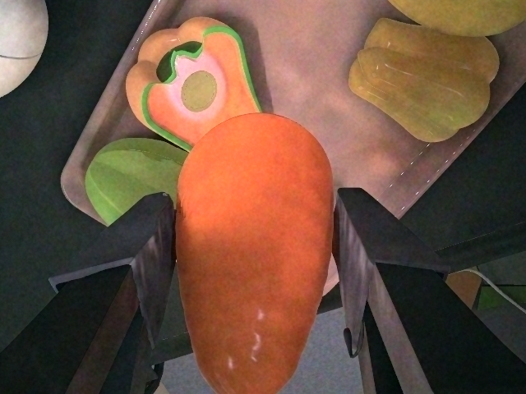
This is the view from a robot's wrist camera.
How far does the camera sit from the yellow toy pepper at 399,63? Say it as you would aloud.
Nine inches.
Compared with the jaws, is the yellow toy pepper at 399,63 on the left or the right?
Right.
